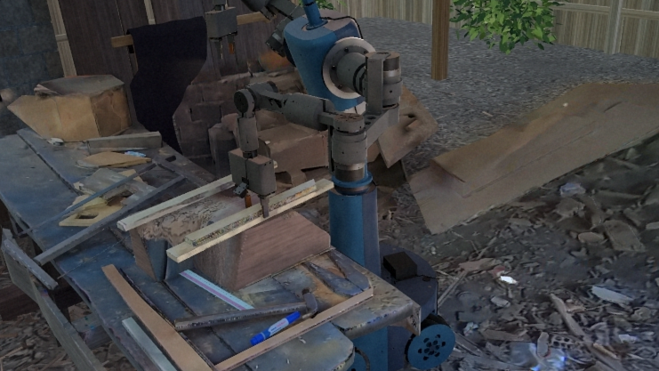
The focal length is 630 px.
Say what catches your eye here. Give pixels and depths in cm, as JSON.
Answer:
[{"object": "thin tan slat", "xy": [341, 307], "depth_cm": 152.8}, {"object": "pale wooden slat", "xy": [175, 254], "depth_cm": 147.8}, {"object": "grey bar", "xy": [55, 250], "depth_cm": 182.4}, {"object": "tan-brown box", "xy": [60, 99], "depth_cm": 263.4}, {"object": "long brown plank", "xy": [172, 342], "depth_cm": 142.6}]

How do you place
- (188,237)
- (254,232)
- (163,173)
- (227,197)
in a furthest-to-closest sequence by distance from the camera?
(163,173) → (227,197) → (254,232) → (188,237)

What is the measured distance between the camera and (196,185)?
2.07m

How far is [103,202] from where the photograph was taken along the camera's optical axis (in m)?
2.06

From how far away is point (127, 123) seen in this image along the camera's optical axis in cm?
283.2

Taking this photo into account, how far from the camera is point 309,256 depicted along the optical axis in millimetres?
1759

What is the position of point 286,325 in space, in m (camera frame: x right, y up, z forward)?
(-0.101, -0.329, 1.478)

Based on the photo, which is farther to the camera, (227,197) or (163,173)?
(163,173)

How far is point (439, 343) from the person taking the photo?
2.14m

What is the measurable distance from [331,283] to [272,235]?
0.20 meters

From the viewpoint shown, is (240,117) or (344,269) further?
(344,269)

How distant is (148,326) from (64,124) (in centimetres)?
150.7

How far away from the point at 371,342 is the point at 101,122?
1.52 metres

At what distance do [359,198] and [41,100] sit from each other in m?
1.59

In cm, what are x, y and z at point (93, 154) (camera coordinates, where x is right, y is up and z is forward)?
(-94.9, 12.5, 252.4)

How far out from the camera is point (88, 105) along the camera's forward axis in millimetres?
2650

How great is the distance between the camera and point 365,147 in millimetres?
1351

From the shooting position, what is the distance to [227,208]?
5.619 ft
